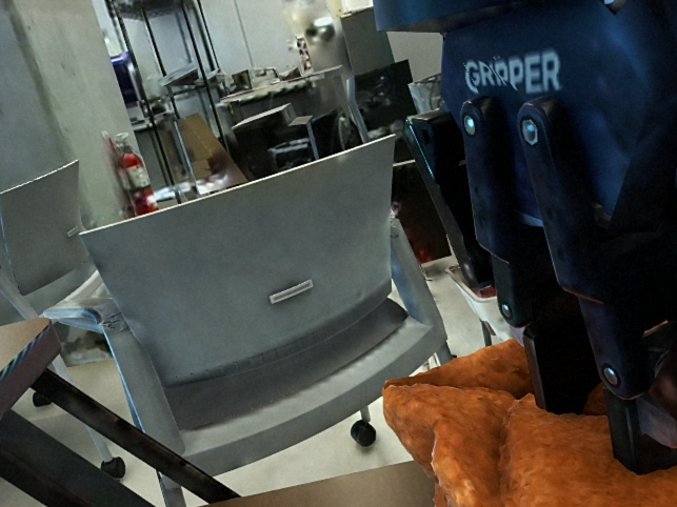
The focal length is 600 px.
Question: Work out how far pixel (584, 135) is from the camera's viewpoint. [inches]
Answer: 4.5 inches

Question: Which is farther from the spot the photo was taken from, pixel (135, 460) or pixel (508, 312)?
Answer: pixel (135, 460)

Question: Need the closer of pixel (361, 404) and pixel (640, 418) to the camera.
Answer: pixel (640, 418)

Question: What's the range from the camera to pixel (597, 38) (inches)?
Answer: 4.0 inches

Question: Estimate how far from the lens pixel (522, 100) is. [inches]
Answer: 5.1 inches

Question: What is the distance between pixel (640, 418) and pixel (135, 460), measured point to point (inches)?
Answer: 68.4 inches

